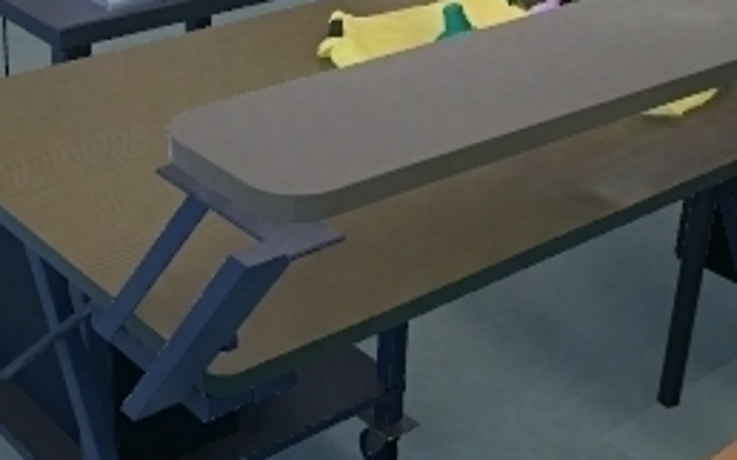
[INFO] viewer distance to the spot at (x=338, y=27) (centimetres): 110.5
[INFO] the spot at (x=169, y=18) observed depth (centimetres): 119.4
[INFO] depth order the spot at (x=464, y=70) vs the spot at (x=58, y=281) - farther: spot at (x=58, y=281)
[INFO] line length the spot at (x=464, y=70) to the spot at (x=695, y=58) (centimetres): 13.7
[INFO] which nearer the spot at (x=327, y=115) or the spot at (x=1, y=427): spot at (x=327, y=115)
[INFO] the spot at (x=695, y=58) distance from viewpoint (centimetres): 75.3
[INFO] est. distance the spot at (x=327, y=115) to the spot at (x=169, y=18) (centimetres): 57.2
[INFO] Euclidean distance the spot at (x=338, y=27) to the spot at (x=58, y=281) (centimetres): 34.9
